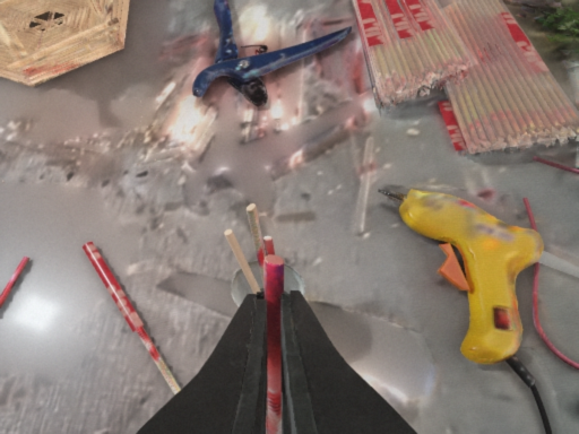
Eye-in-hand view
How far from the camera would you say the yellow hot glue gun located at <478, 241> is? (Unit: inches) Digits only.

10.9

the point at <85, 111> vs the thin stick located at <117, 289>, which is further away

point at <85, 111>

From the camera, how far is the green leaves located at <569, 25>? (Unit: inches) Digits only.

16.6

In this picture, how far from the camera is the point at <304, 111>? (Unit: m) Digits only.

0.374

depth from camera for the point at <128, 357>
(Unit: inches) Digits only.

10.1

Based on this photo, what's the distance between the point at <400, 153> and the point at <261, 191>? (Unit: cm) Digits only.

13.6

